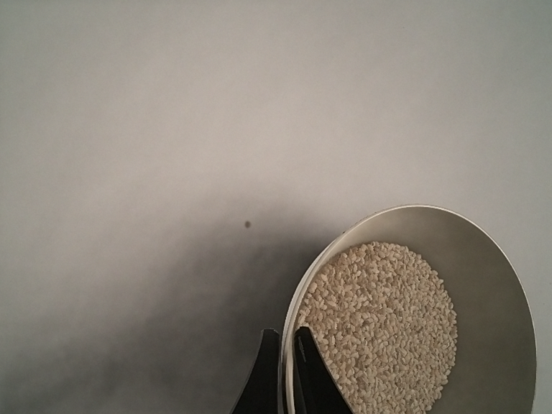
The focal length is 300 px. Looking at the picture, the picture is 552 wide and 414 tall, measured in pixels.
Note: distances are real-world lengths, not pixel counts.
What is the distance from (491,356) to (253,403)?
0.447 feet

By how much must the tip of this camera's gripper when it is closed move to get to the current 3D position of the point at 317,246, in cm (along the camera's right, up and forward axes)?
(2.0, 3.4, 5.8)

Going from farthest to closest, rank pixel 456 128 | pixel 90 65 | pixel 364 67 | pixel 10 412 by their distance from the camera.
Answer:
pixel 456 128 > pixel 364 67 > pixel 90 65 > pixel 10 412

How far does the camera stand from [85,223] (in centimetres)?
13.8

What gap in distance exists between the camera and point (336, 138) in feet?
0.615

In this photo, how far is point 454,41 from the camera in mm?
233

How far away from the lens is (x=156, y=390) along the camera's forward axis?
0.456 feet

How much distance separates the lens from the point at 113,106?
0.148 meters

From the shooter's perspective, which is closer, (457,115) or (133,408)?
(133,408)

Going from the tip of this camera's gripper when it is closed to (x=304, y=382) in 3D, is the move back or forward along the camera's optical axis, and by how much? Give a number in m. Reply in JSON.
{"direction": "back", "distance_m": 0.027}

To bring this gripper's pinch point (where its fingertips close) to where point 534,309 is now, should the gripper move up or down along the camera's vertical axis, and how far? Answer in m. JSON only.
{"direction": "down", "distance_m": 0.021}

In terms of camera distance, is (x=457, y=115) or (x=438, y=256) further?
(x=457, y=115)

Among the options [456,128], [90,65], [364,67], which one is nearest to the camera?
[90,65]

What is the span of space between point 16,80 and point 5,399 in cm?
13.6

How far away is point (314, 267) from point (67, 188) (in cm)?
11.7

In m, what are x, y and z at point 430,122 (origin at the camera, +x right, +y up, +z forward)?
(0.110, 0.060, 0.214)

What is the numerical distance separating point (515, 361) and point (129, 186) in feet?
0.670

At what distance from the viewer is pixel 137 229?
0.145 meters

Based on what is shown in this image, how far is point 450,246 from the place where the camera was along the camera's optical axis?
0.151 meters

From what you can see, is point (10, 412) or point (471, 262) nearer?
point (10, 412)

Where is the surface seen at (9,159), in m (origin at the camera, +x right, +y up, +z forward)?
(-0.116, 0.021, 0.131)

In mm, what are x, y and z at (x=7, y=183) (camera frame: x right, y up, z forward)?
(-116, 10, 130)

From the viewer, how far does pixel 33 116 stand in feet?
0.447

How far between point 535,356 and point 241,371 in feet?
0.456

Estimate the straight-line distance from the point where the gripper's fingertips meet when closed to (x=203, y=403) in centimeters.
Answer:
6.2

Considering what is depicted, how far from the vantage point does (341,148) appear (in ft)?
0.616

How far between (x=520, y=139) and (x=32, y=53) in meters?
0.329
